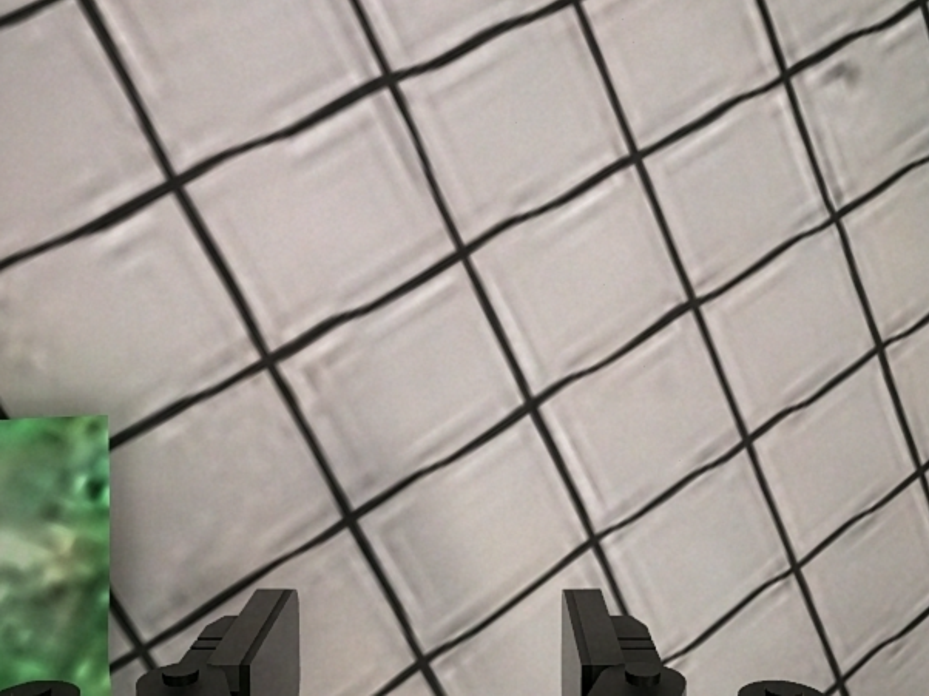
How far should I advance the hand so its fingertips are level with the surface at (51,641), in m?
0.009 m
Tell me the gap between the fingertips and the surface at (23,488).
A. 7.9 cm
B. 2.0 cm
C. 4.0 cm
A
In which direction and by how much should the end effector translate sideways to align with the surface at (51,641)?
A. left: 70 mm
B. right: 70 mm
A
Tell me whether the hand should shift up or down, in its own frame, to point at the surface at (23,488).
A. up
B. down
A
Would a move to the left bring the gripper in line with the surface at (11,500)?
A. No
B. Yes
B
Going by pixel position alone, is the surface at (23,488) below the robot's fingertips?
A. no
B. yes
A
